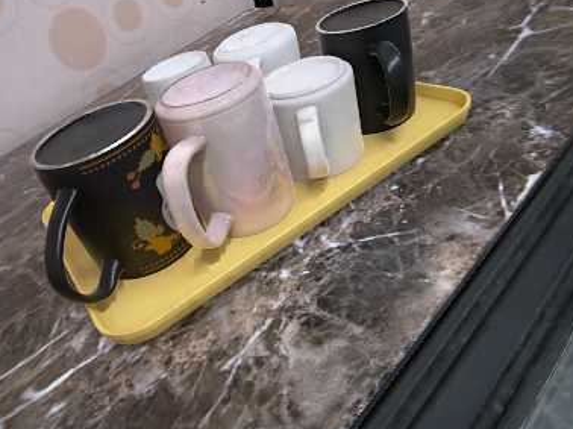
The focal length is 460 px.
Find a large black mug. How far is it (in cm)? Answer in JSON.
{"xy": [97, 158], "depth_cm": 30.9}
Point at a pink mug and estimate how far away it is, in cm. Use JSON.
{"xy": [234, 161], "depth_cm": 33.0}
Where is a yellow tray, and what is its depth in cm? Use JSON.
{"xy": [141, 319], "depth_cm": 33.8}
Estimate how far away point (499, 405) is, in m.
0.23
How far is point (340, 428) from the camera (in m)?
0.23
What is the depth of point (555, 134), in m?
0.36
